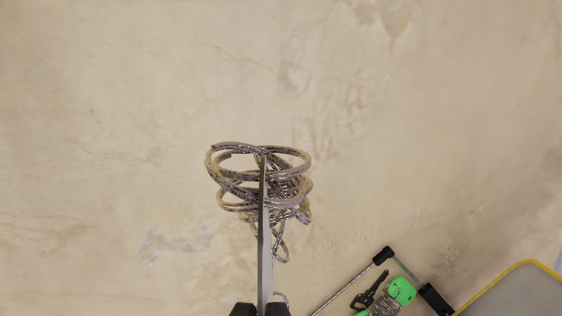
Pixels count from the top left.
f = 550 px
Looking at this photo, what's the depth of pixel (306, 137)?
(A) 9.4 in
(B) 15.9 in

B

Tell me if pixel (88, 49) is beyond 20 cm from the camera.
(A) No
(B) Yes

B

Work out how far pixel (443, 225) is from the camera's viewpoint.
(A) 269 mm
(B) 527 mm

B

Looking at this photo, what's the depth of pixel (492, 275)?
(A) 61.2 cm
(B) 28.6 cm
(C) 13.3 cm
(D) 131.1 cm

A

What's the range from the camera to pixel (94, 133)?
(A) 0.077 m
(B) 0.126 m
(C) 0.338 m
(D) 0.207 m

C

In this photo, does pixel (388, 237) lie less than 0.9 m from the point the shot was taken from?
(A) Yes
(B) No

A

